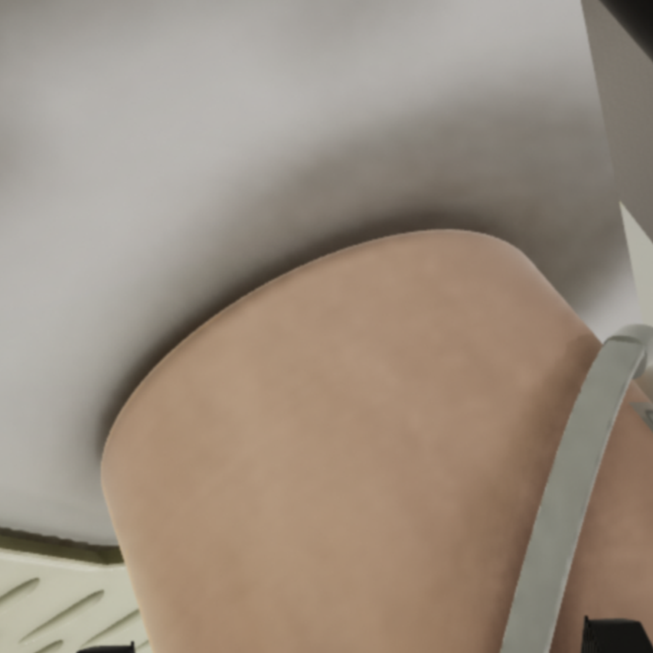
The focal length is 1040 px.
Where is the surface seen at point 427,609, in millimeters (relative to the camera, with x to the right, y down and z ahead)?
(21, 58, 214)

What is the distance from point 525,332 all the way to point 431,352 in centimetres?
2.8

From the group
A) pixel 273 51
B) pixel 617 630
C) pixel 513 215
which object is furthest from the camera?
pixel 513 215

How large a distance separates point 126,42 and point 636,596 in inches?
5.84

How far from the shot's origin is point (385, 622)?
0.216 m

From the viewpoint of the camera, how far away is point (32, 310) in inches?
9.44

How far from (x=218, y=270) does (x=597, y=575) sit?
0.116 m

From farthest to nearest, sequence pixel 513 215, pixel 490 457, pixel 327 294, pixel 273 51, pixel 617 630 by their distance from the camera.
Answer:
pixel 513 215 → pixel 327 294 → pixel 490 457 → pixel 273 51 → pixel 617 630

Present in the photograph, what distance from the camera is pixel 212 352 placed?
10.20 inches

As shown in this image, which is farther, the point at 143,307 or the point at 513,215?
the point at 513,215

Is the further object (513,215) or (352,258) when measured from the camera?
(513,215)

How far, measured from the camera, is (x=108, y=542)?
1.194 feet

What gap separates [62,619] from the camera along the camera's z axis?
383 mm

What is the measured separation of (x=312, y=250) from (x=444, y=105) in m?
0.052

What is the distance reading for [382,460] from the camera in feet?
0.760

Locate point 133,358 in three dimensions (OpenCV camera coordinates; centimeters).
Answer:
(-5.1, 0.8, 27.5)

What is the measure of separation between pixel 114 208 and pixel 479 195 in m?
0.109

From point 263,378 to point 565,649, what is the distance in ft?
0.305

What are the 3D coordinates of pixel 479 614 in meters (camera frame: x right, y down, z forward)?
(0.031, 0.059, 0.211)

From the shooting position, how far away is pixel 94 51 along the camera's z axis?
18.8 centimetres

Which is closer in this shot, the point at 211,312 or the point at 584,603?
the point at 584,603

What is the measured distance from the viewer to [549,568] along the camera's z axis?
0.198 m

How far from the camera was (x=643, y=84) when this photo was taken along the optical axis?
1743 mm
